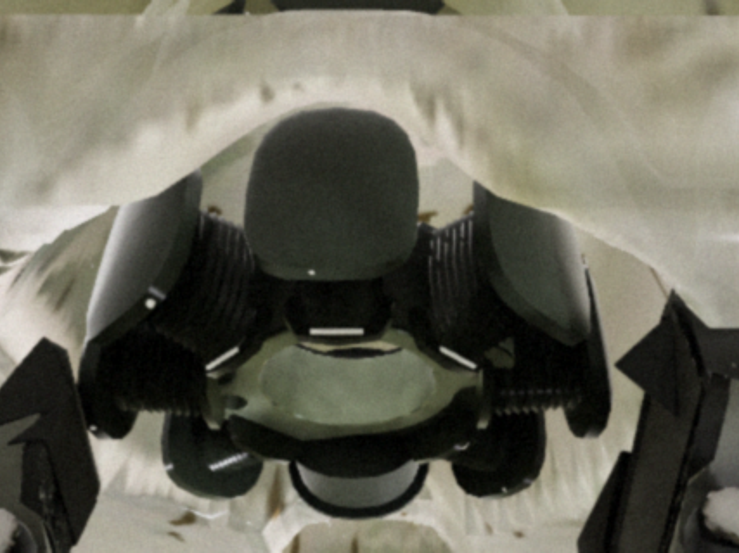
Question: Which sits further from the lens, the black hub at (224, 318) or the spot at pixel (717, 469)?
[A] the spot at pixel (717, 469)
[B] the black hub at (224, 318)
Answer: [B] the black hub at (224, 318)

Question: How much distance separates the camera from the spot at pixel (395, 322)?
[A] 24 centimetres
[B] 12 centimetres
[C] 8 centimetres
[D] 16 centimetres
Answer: [B] 12 centimetres

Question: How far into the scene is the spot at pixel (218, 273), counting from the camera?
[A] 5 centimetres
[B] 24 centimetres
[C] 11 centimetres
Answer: [C] 11 centimetres

